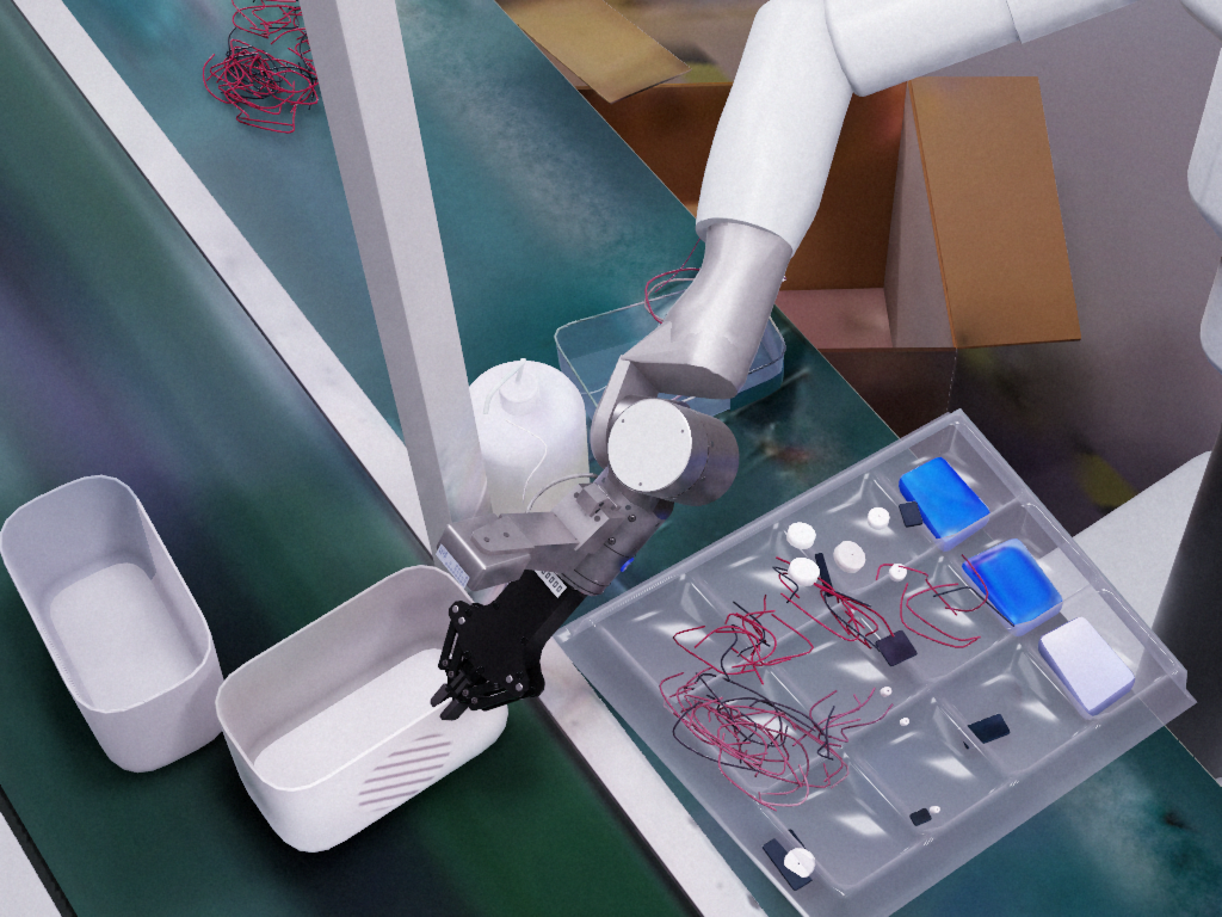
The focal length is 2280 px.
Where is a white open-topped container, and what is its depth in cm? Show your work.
Location: (308, 721)
Edges: (314, 621), (419, 792)
Size in pixels = sqrt((419 - 314)^2 + (792 - 621)^2) = 201 px
Actual size: about 15.4 cm
Depth = focal length * actual size / size in pixels = 2280 * 15.4 / 201 = 174.7 cm
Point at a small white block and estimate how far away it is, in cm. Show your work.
Location: (1094, 678)
Edges: (1057, 627), (1116, 700)
Size in pixels = sqrt((1116 - 1057)^2 + (700 - 627)^2) = 94 px
Actual size: about 7.4 cm
Depth = focal length * actual size / size in pixels = 2280 * 7.4 / 94 = 179.5 cm
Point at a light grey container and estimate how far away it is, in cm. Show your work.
Location: (146, 665)
Edges: (52, 489), (187, 754)
Size in pixels = sqrt((187 - 52)^2 + (754 - 489)^2) = 297 px
Actual size: about 23.5 cm
Depth = focal length * actual size / size in pixels = 2280 * 23.5 / 297 = 180.4 cm
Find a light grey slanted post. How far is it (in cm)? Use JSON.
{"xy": [386, 191], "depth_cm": 139.3}
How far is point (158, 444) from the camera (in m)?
1.951
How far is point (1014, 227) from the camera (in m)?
2.517
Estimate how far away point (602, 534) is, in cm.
159.7
